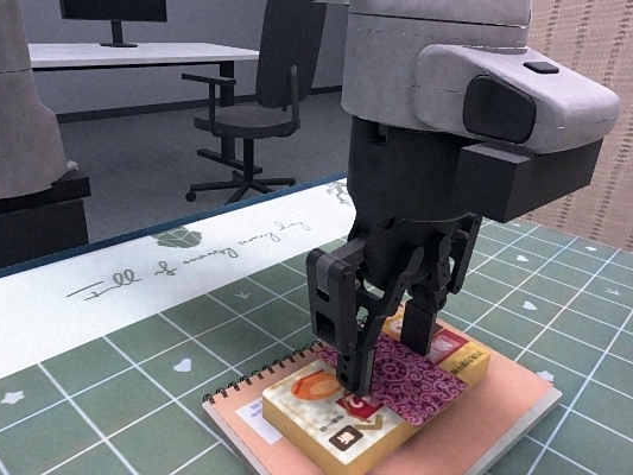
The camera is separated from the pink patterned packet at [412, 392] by 12.5 inches.
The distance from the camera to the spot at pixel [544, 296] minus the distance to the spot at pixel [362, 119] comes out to 9.8 inches.
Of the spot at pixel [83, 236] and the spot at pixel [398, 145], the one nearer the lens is the spot at pixel [398, 145].
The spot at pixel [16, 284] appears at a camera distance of 18.5 inches.
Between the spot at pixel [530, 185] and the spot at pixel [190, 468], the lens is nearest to the spot at pixel [530, 185].
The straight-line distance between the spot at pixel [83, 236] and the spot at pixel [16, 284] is 9.0 inches.
